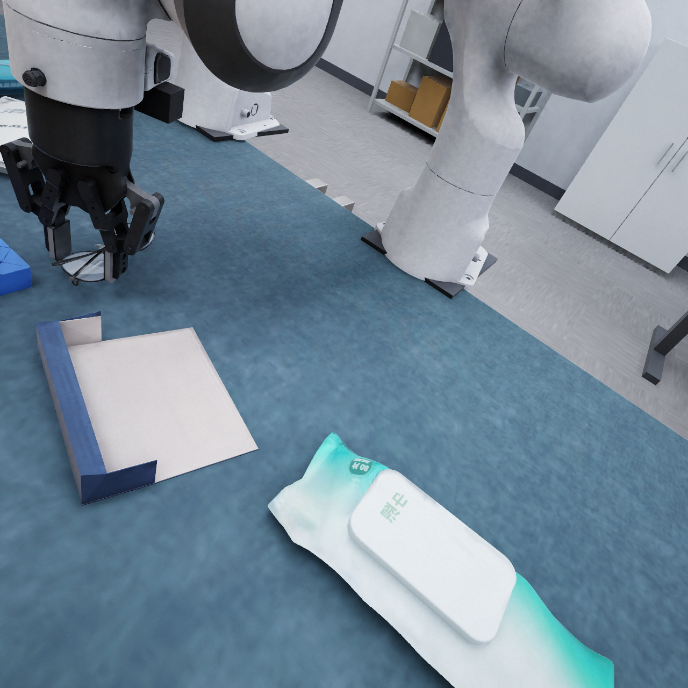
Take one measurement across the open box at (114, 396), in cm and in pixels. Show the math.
Physical size ≈ 14.3 cm
Endpoints: (56, 414), (214, 367)
Size in pixels = sqrt((214 - 56)^2 + (414 - 367)^2) = 165 px
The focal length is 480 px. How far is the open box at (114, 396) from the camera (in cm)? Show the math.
Depth = focal length * physical size / size in pixels = 480 * 14.3 / 165 = 41.6 cm
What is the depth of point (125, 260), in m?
0.464
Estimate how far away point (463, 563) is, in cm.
35.2
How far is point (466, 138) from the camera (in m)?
0.611
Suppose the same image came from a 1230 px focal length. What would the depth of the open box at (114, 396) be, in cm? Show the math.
Depth = focal length * physical size / size in pixels = 1230 * 14.3 / 165 = 106.6 cm
